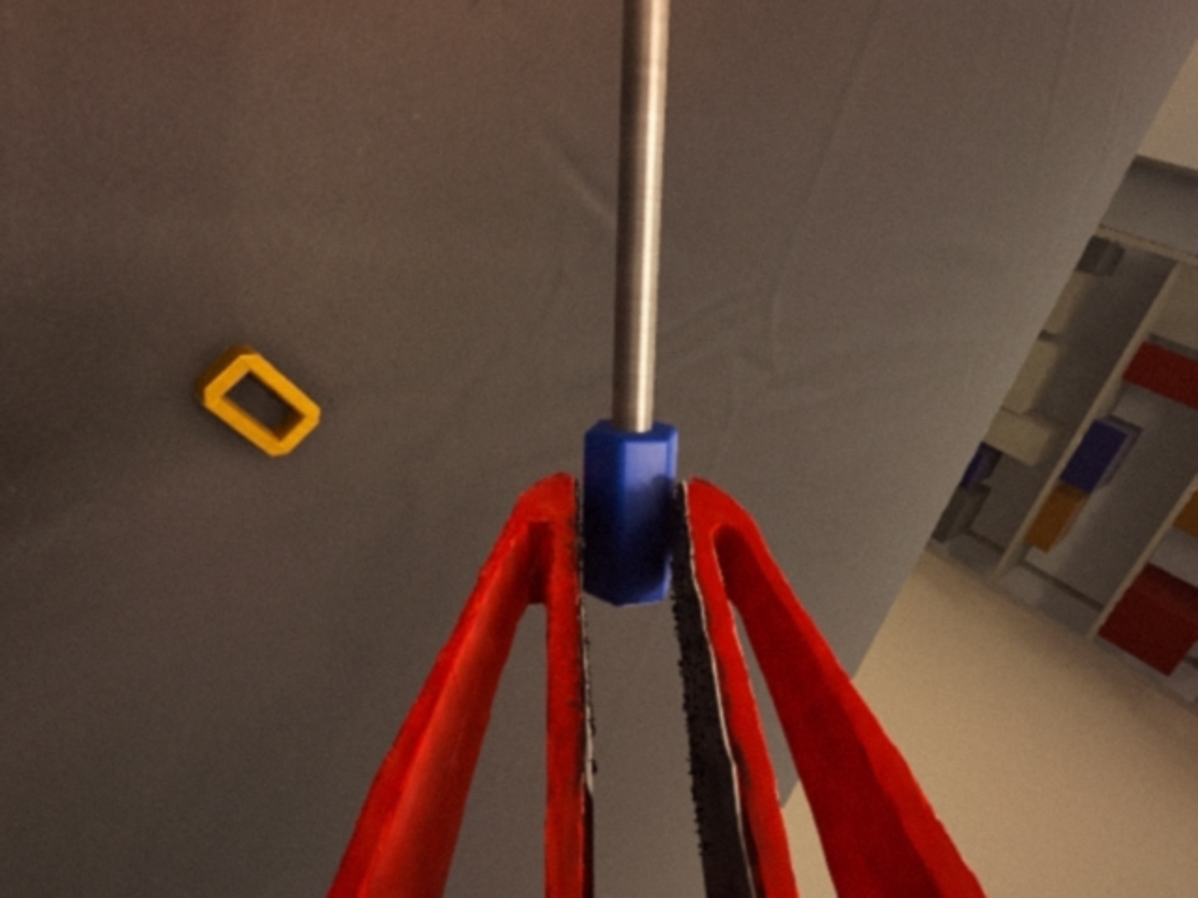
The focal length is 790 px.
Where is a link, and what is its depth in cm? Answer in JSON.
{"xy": [212, 386], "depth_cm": 18.3}
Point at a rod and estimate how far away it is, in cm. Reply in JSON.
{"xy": [641, 513], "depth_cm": 9.6}
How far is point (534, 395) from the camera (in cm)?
27.1
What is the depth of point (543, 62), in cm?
20.9
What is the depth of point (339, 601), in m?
0.256
